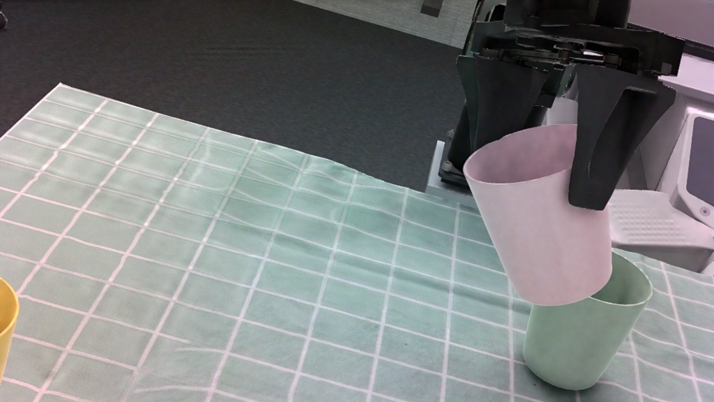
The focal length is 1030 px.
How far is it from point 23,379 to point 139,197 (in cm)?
23.0

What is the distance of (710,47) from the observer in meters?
1.270

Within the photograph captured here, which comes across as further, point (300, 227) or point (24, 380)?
point (300, 227)

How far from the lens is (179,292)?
0.707 meters

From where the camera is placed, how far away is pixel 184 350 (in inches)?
25.76

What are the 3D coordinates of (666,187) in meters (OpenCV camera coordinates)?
(0.343, -0.015, 1.143)

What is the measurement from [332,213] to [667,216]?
0.425 metres

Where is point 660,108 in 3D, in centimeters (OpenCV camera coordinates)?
(15.3, -4.7, 52.1)

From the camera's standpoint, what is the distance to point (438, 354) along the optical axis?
2.346 ft

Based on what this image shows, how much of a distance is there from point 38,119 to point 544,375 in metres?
0.469

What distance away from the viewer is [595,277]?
561 millimetres

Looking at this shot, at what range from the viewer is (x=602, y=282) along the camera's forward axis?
0.567 metres

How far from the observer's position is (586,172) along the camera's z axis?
520 millimetres

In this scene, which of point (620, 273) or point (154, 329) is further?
point (620, 273)

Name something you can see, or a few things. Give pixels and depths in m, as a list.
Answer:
- pink cup (543, 230): 0.541 m

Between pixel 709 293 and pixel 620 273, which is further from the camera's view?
pixel 709 293

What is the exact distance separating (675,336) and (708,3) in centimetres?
79.6

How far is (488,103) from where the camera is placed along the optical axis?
586mm
